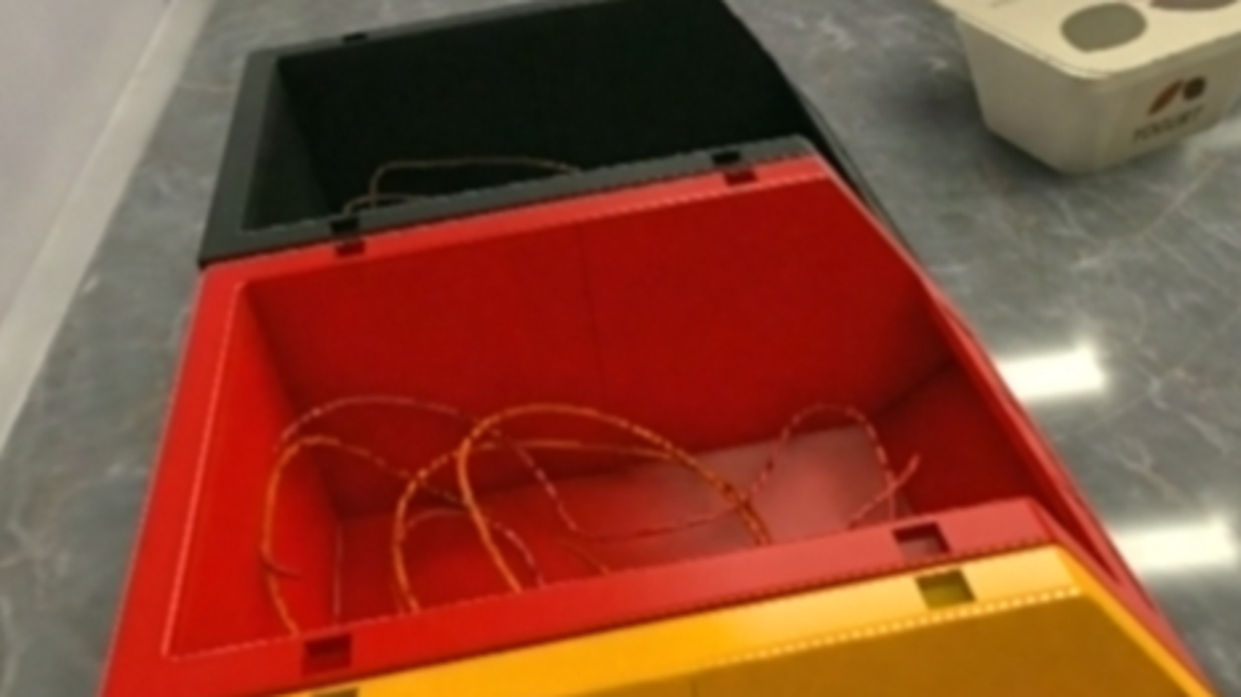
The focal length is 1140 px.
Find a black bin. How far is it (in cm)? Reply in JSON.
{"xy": [645, 107], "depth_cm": 36.7}
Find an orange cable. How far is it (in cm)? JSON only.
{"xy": [488, 544], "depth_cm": 23.1}
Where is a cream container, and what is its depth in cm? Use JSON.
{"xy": [1157, 73], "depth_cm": 35.5}
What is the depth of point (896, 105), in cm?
43.8
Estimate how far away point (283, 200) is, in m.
0.31
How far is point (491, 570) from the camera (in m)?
0.27
